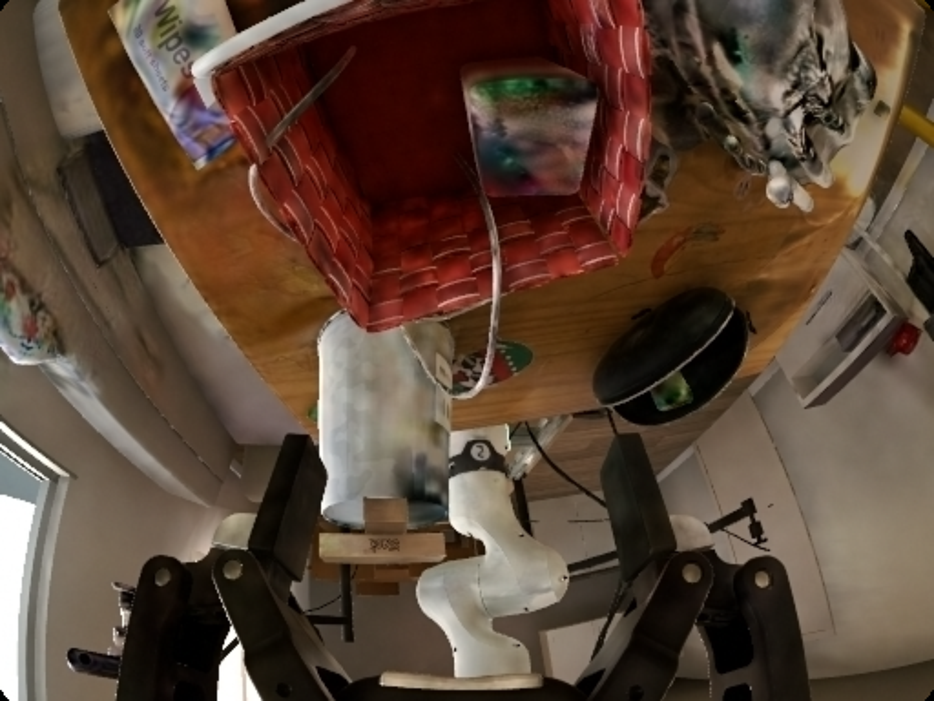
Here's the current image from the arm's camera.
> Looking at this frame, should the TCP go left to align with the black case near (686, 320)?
No.
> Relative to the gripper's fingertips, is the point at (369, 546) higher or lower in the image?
In the image, the point at (369, 546) appears lower than the gripper's fingertips.
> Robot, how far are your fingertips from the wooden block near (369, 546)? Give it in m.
My estimate: 0.140 metres.
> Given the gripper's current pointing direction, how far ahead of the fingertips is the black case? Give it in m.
About 0.158 metres, forward only.
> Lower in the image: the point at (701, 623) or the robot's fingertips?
In the image, the point at (701, 623) appears lower than the robot's fingertips.
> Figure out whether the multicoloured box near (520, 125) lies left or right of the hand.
Confirmed: right.
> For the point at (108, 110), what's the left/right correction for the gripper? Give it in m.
0.204 metres left, roughly.
